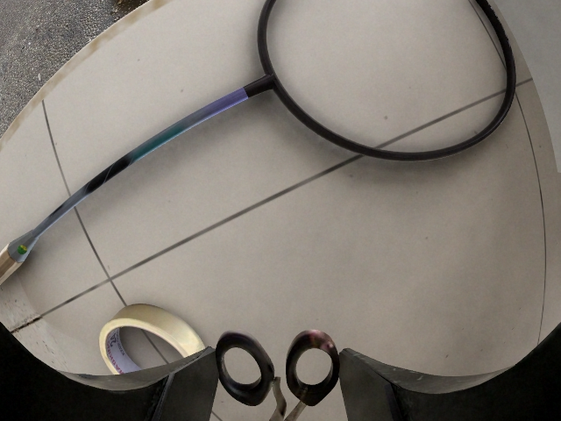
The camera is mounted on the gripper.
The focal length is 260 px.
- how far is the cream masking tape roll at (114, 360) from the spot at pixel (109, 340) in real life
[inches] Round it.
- 1 in
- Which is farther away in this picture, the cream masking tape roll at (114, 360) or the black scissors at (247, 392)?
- the cream masking tape roll
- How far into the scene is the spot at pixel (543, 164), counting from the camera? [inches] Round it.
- 7 in
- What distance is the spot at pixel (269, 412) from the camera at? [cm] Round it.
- 20 cm
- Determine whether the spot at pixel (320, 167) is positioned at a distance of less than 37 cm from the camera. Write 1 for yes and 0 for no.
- 1
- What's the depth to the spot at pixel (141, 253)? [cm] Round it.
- 17 cm
